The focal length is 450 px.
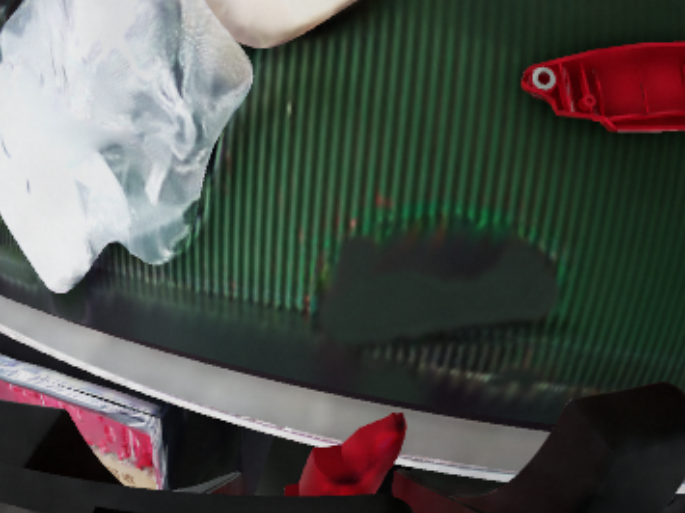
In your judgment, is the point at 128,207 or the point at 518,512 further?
the point at 128,207

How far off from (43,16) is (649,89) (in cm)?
34.4

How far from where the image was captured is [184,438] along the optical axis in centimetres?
52.2

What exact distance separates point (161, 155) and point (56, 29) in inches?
4.22

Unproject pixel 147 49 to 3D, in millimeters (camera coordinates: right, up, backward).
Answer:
(-98, 106, -197)

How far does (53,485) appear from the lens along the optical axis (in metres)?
0.03

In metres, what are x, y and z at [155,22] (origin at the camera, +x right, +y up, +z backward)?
(-0.095, 0.120, -0.194)

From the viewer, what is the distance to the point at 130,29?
192mm

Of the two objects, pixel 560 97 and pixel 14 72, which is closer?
pixel 560 97

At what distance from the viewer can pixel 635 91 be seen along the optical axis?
17.5 centimetres

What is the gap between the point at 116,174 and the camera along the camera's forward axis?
0.785ft

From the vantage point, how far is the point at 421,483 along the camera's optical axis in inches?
4.41

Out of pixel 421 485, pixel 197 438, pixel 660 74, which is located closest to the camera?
pixel 421 485

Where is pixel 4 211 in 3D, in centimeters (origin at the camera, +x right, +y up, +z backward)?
(-24.7, 3.3, -26.3)

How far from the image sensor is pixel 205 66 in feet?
0.63

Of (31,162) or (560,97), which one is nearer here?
(560,97)

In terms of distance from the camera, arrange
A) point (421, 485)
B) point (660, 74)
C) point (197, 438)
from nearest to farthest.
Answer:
point (421, 485) → point (660, 74) → point (197, 438)

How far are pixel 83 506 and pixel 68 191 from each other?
0.908 ft

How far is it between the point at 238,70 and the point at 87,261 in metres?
0.16

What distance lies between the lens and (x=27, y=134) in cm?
24.2

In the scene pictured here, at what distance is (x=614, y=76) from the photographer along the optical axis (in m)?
0.18

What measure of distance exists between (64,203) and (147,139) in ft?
0.30
